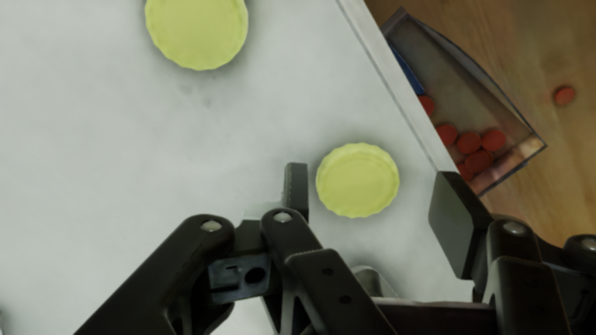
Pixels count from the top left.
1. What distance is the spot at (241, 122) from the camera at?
172 millimetres
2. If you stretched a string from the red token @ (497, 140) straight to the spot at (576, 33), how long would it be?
293 millimetres
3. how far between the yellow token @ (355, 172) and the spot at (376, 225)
33 millimetres
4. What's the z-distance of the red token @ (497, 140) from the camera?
644 millimetres
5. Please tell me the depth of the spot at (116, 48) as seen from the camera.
157 millimetres
